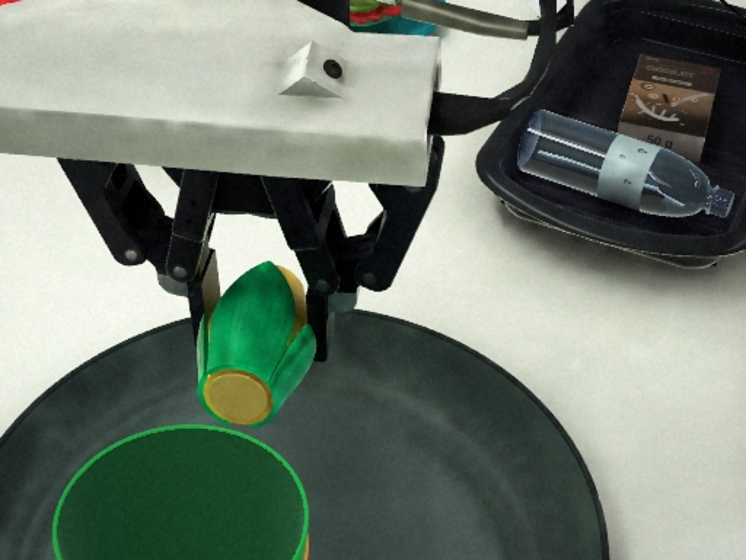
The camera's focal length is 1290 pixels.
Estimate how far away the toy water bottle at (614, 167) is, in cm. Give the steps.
True size: about 11.7 cm
Endpoints: (521, 136), (731, 206)
Size in the image = sqrt((731 - 521)^2 + (206 - 136)^2) = 221 px
Distance from the camera = focal length * true size / size in the image = 1290 * 11.7 / 221 = 68.3 cm
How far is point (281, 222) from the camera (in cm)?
45.7
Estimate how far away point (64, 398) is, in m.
0.55
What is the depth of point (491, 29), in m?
0.40
